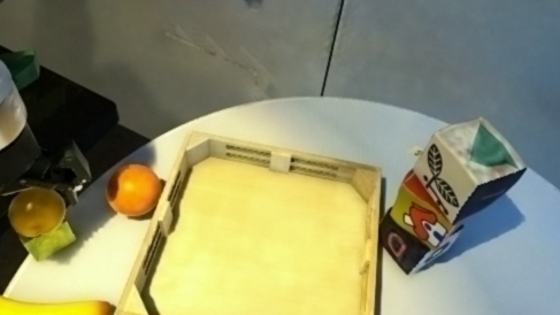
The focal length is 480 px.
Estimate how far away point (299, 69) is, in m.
1.37
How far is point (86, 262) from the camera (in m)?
0.64
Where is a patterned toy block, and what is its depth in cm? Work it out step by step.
Position in the image: (412, 194)
Edges: (398, 190), (450, 234)
Size in pixels = sqrt((450 - 398)^2 + (234 - 190)^2) = 68 px
Physical size ≈ 8.0 cm
Depth = focal length * physical size / size in pixels = 480 * 8.0 / 68 = 56.5 cm
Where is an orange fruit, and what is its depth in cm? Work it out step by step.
Position in the image: (132, 198)
Edges: (105, 190), (160, 190)
Size in pixels = 160 - 105 = 55 px
Physical size ≈ 7.1 cm
Depth = focal length * physical size / size in pixels = 480 * 7.1 / 55 = 62.0 cm
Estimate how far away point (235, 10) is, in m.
1.33
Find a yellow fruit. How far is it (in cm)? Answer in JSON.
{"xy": [28, 213], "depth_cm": 56.4}
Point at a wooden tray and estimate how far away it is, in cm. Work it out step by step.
Position in the image: (258, 252)
Edges: (148, 228), (375, 274)
Size in pixels = sqrt((375 - 148)^2 + (274 - 228)^2) = 232 px
Physical size ≈ 30.0 cm
Depth = focal length * physical size / size in pixels = 480 * 30.0 / 232 = 62.1 cm
